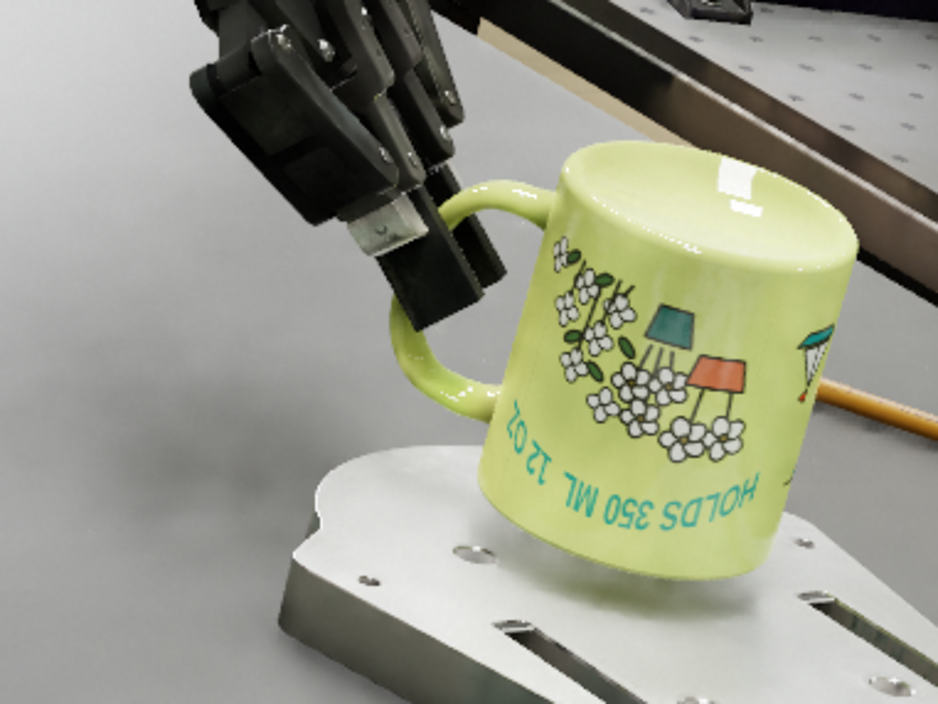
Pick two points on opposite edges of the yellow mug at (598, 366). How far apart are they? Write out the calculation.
Real size ≈ 12.0 cm
Opposite edges: (548, 543), (662, 142)
Size in the image = sqrt((662 - 548)^2 + (543 - 142)^2) = 417 px
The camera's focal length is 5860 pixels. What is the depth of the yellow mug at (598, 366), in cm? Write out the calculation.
Distance = focal length * real size / size in the image = 5860 * 12.0 / 417 = 168.6 cm
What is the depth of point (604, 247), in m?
1.576
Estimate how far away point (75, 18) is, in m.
2.083
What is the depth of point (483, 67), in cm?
214.7
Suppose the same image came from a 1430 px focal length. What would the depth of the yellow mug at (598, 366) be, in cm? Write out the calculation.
Distance = focal length * real size / size in the image = 1430 * 12.0 / 417 = 41.2 cm
